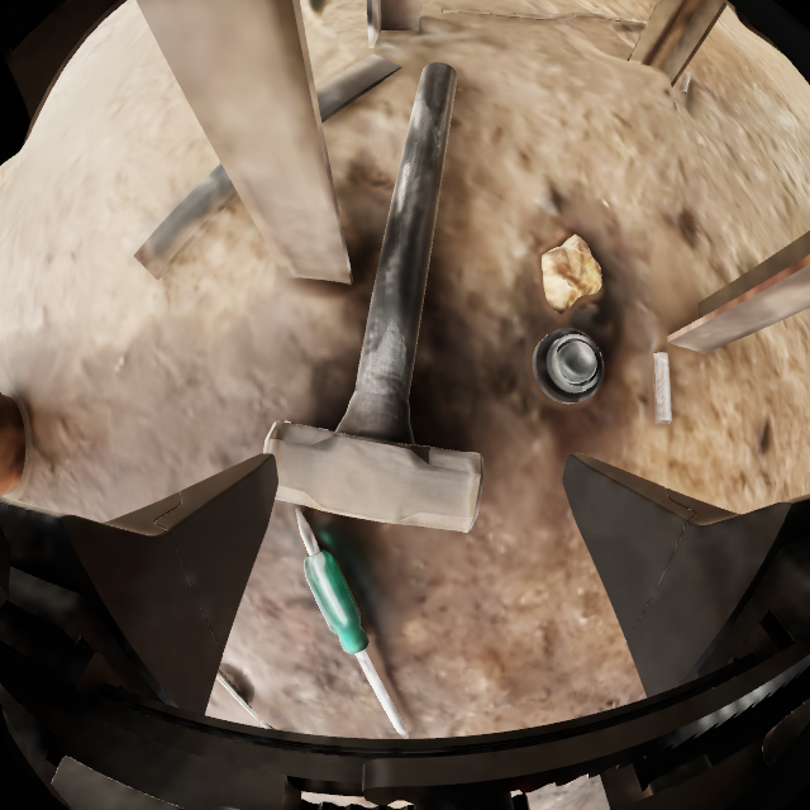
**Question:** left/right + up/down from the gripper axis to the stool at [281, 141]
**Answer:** Left: 4.3 centimetres, up: 10.0 centimetres.

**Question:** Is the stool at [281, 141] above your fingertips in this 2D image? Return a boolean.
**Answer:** True.

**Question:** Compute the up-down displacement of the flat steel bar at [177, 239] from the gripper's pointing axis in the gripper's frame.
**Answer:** Up: 8.6 centimetres.

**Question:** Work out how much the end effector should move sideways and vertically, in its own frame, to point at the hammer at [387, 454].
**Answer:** Left: 1.2 centimetres, down: 2.2 centimetres.

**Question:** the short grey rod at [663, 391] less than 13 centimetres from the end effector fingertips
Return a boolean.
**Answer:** False

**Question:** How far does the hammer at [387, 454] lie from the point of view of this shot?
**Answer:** 16.8 centimetres.

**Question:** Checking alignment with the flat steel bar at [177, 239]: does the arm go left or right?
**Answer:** Left.

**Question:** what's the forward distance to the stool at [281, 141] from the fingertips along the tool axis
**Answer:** 2.3 centimetres.

